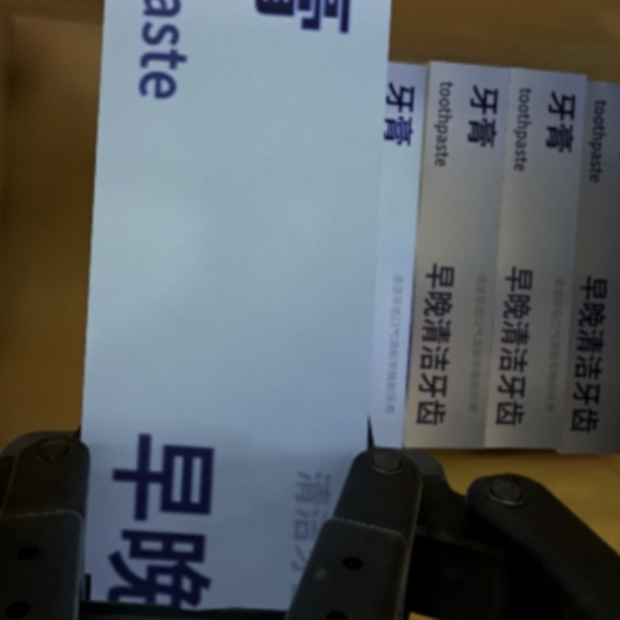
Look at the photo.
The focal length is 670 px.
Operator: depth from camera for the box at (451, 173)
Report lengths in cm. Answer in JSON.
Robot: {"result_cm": 38.6}
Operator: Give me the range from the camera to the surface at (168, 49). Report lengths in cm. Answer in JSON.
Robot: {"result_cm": 10.8}
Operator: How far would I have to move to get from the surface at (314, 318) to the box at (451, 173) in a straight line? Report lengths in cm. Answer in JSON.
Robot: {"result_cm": 29.4}
